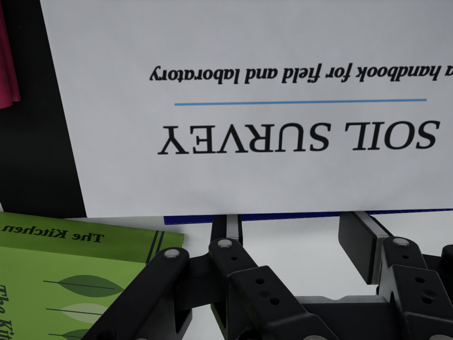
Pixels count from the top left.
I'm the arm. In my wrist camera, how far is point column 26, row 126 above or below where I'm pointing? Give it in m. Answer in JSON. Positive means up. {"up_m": 0.035}
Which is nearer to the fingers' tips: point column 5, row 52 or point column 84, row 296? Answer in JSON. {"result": "point column 84, row 296"}
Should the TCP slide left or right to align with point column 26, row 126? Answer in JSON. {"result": "left"}
